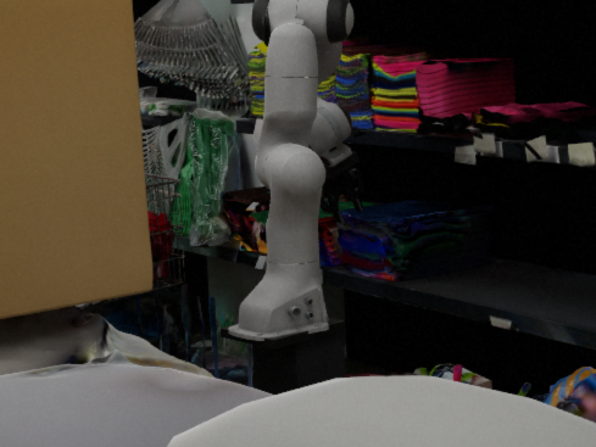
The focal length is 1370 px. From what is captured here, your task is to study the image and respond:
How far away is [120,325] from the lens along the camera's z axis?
14.893 feet

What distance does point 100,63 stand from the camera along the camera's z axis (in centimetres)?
255.7

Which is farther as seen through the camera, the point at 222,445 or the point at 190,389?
the point at 190,389

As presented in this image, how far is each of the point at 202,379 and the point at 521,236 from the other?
162.0cm

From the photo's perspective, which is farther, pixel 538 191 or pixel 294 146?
pixel 538 191

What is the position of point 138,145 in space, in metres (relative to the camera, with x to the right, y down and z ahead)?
(-0.301, -0.147, 2.591)

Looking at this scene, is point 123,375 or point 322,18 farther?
point 322,18

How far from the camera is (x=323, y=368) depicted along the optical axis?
2.909 metres

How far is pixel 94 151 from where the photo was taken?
2.539 m

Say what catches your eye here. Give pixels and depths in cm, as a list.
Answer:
- pink cloth [507, 115]: 300.2 cm
- folded blue cloth [411, 214]: 339.7 cm

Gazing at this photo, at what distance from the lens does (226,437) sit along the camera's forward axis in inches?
59.82

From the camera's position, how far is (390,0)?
3832 mm

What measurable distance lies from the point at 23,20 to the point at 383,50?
4.095 feet

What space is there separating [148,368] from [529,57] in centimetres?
160.2

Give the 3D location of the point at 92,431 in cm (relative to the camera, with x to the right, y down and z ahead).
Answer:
(-27.8, 28.1, 185.2)

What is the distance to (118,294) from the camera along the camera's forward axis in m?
2.548

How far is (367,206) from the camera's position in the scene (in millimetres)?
3557

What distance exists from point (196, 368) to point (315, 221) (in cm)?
45.0
